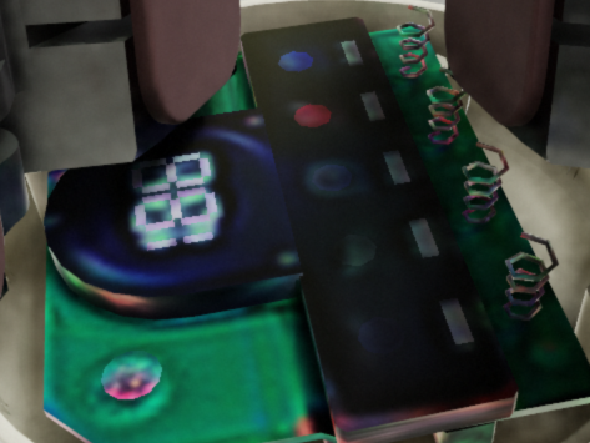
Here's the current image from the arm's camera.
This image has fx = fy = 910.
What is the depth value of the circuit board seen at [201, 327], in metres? Around 0.119 metres
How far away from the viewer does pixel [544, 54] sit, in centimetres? Around 10.8 centimetres
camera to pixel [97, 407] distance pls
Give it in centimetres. Around 11.2 centimetres
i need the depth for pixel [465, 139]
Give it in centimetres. Around 14.3 centimetres
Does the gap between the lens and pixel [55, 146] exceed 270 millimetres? Nope
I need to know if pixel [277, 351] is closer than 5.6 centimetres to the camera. Nope
